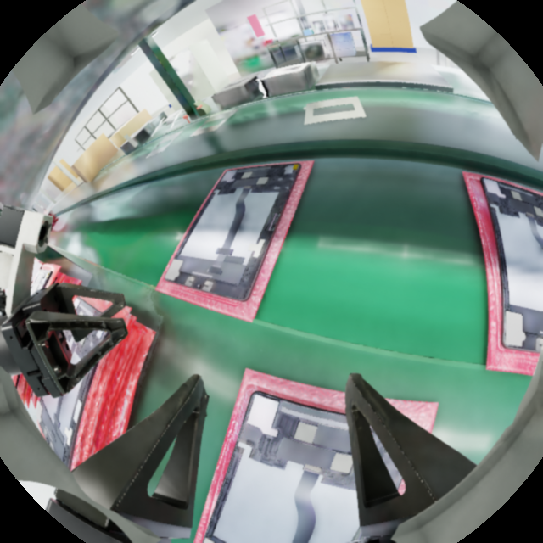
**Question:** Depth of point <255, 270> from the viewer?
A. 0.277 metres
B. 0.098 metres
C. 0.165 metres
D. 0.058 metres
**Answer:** A

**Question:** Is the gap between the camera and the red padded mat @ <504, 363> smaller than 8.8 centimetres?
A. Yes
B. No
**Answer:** B

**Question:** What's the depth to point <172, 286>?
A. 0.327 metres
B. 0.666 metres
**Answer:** A

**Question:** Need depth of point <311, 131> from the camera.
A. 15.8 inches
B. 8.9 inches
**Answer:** A

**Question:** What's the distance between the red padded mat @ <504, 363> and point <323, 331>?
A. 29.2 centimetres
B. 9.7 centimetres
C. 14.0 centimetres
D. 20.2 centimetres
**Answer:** D

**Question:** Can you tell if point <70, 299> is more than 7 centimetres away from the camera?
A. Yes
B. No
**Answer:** A

